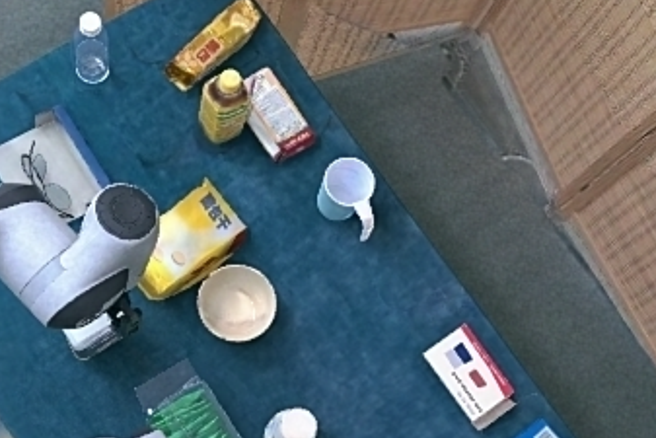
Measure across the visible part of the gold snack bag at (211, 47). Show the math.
True size ≈ 17.8 cm
Opposite edges: (177, 83), (254, 5)
Apparent size = √((254 − 177)² + (83 − 5)²) = 110 px
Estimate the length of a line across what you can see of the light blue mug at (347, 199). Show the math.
True size ≈ 7.8 cm
Opposite edges: (317, 199), (367, 199)
Apparent size = 367 − 317 = 50 px
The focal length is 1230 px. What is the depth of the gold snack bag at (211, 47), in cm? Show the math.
Distance from the camera = focal length × true size / apparent size = 1230 × 17.8 / 110 = 199.0 cm
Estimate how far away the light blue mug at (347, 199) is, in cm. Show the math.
Distance from the camera = focal length × true size / apparent size = 1230 × 7.8 / 50 = 191.9 cm
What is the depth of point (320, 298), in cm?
193.3
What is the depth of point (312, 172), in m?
1.98
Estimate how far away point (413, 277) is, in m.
1.97
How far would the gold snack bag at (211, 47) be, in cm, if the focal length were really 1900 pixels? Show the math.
Distance from the camera = focal length × true size / apparent size = 1900 × 17.8 / 110 = 307.5 cm
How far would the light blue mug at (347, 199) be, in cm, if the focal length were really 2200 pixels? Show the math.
Distance from the camera = focal length × true size / apparent size = 2200 × 7.8 / 50 = 343.2 cm
